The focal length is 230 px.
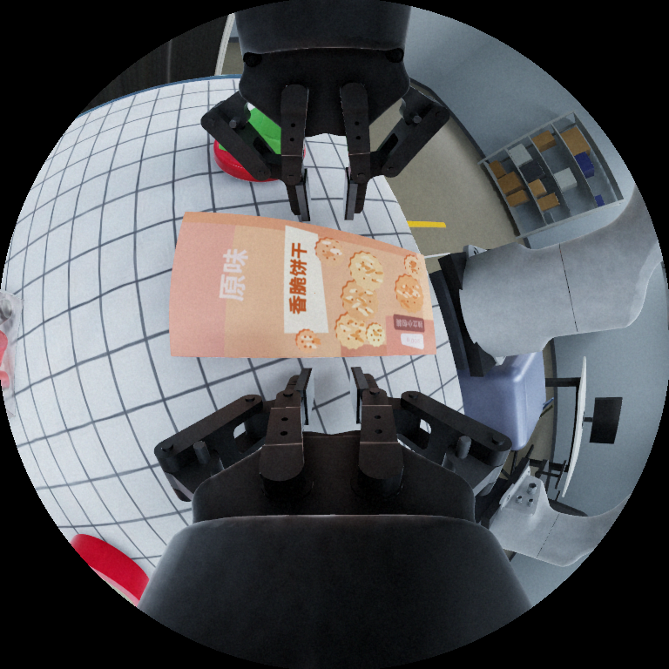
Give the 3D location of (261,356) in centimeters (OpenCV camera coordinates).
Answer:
(-4.3, 1.3, 13.1)

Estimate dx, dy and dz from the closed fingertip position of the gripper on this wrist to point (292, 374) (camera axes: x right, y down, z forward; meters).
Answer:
(-0.032, -0.001, 0.033)

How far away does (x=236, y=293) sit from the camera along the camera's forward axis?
5.04 inches

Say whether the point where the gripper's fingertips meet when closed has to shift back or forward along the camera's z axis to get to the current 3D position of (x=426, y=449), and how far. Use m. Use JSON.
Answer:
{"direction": "back", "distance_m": 0.060}

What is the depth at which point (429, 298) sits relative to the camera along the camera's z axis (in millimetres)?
196

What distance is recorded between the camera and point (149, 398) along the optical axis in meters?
0.132

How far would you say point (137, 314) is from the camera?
133 mm

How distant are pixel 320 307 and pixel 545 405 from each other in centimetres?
59.8

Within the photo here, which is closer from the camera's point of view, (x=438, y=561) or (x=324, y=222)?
(x=438, y=561)

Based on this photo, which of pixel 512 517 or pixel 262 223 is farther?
pixel 512 517

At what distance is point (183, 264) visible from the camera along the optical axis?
11.5cm

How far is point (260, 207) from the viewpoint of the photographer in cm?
18.3

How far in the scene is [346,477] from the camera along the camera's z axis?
58 mm

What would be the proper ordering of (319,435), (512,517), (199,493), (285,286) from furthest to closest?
(512,517), (285,286), (319,435), (199,493)

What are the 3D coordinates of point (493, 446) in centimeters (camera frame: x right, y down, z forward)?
(5.5, 3.9, 6.1)

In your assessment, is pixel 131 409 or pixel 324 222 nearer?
pixel 131 409

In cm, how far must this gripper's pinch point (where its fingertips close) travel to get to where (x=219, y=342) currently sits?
7.5

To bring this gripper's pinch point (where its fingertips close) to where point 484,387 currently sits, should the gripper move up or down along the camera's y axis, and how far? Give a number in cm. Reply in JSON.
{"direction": "down", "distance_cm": 7.1}

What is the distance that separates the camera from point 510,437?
1.142ft

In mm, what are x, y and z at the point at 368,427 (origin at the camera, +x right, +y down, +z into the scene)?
(12, 32, 75)

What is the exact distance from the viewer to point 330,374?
19.7cm

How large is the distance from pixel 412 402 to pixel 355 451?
42 millimetres

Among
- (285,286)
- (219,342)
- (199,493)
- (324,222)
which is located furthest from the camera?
(324,222)

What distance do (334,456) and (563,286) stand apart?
261 millimetres

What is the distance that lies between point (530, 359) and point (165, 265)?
58.1 cm

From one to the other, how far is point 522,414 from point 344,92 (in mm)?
516

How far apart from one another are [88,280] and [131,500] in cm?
18.9
